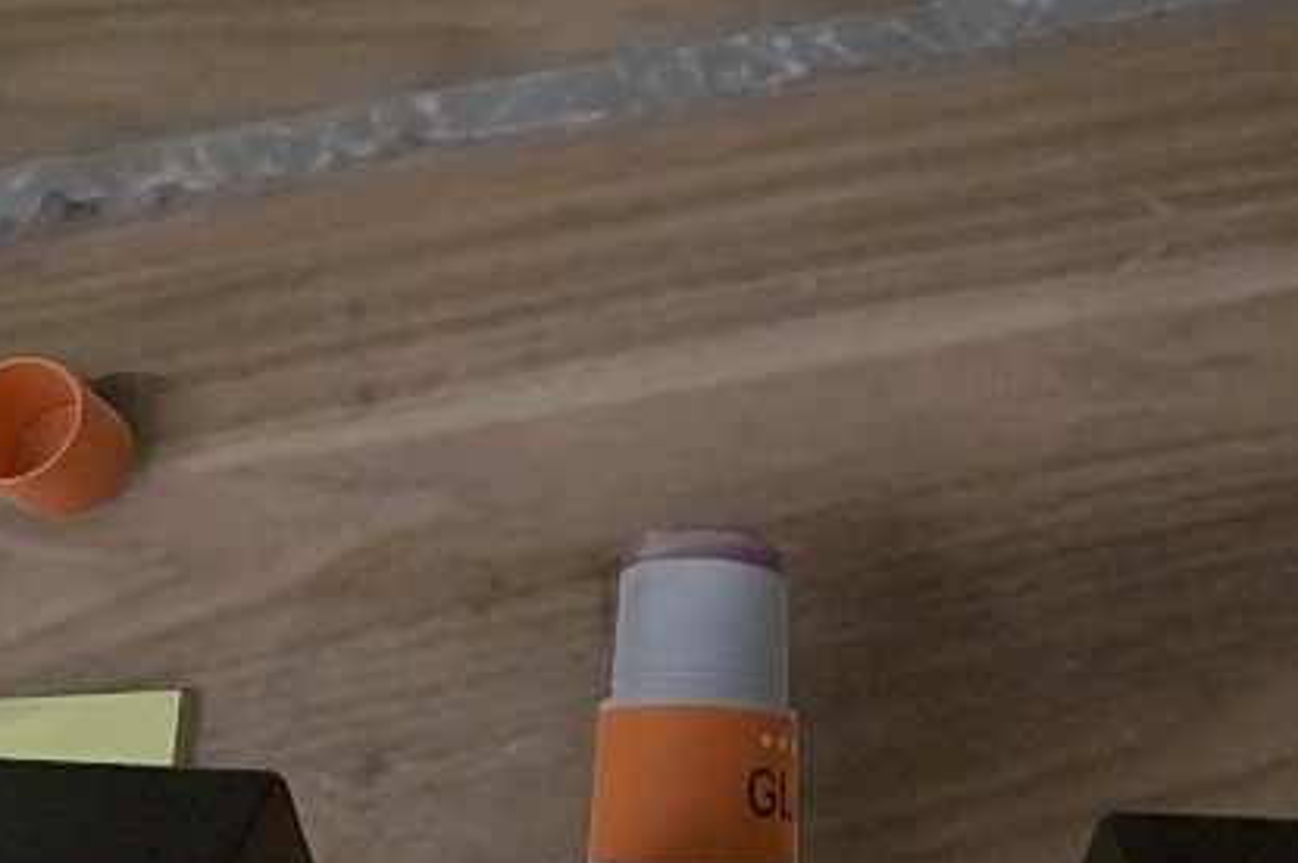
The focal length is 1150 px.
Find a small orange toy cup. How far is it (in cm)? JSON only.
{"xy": [86, 445], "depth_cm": 23.6}
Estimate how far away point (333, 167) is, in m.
0.285
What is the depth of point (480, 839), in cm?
22.3
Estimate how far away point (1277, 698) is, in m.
0.230
